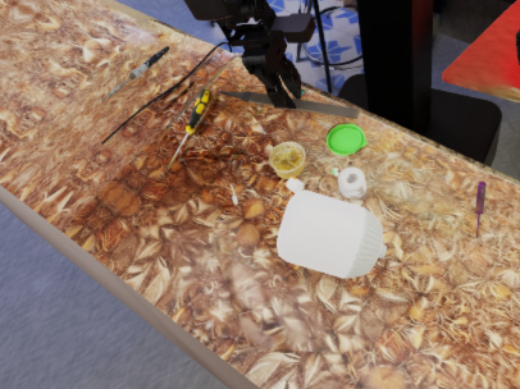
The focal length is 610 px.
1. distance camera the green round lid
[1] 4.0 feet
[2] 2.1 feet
[1]
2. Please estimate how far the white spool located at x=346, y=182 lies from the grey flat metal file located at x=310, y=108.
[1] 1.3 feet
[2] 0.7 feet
[2]
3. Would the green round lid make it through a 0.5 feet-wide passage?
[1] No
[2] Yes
[2]
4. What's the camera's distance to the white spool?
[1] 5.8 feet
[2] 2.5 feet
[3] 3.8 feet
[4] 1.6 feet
[3]
